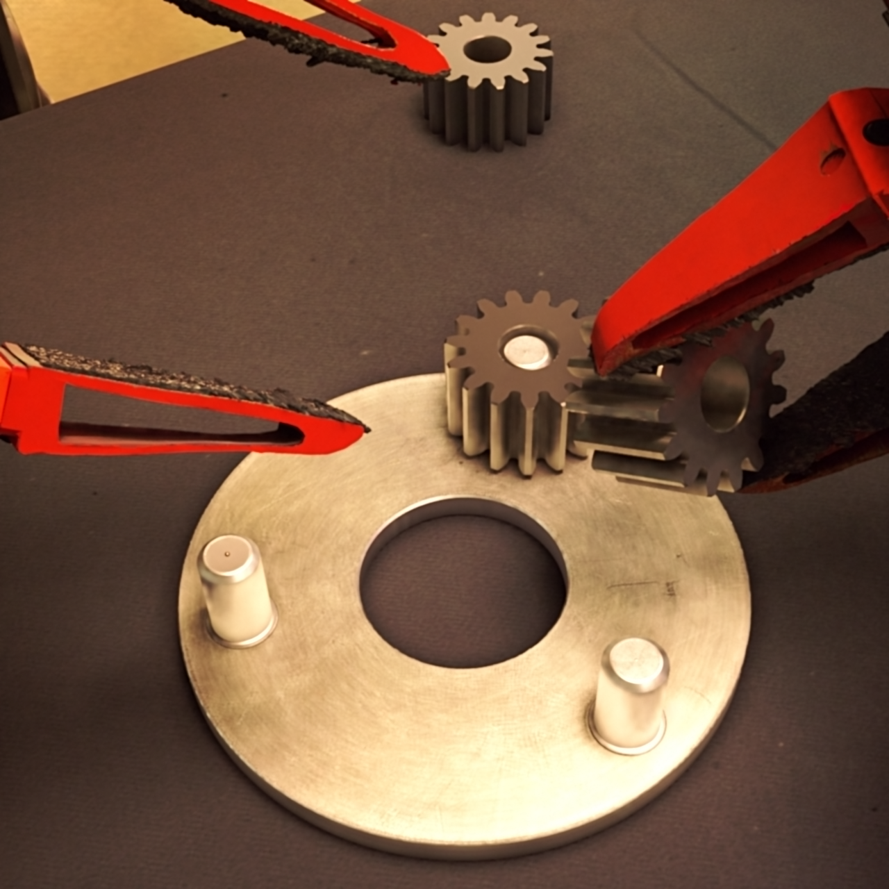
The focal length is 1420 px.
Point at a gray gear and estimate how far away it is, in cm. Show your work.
Pixel: (503, 70)
Edge pixels: (485, 143), (490, 13)
Size in the image = √((490 - 485)² + (143 - 13)²) = 130 px
Actual size ≈ 4.4 cm
Distance = focal length · actual size / size in the image = 1420 · 4.4 / 130 = 48.1 cm
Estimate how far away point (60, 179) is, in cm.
45.9
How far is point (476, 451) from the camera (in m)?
0.366
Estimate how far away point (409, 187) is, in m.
0.453
